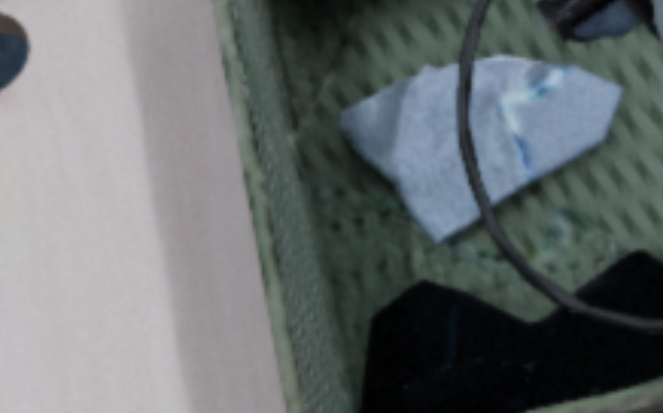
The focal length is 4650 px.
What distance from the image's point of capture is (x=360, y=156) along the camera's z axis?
1965 millimetres

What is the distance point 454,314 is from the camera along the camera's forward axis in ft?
6.212

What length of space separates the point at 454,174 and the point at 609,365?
0.428 feet

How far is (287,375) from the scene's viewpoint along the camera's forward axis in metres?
1.774

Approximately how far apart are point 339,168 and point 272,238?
0.514 ft

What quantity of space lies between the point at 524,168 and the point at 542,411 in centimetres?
21.4

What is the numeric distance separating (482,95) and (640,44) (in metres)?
0.075

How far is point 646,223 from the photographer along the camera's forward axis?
1915mm

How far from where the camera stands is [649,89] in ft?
6.402

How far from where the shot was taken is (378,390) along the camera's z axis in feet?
6.209

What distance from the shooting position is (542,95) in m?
1.951

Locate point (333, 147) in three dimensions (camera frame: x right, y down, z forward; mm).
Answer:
(1, -25, 1971)

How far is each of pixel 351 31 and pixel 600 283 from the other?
19.0 centimetres

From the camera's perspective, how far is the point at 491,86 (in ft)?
6.371

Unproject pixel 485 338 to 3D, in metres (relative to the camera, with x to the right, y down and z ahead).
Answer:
(0.062, 0.054, 1.883)

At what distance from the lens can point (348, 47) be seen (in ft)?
6.550

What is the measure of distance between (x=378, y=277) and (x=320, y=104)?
0.095 m

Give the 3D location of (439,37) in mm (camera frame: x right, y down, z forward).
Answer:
(46, -72, 1988)
